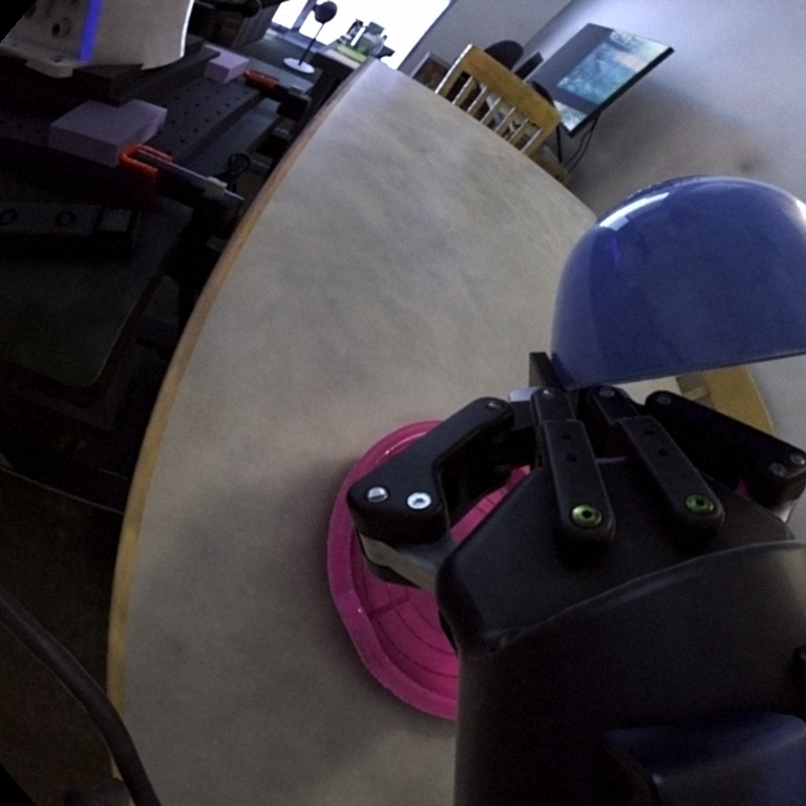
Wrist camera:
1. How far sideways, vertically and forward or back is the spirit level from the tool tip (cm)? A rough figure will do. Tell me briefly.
The spirit level is 30 centimeters left, 10 centimeters up and 1 centimeter forward.
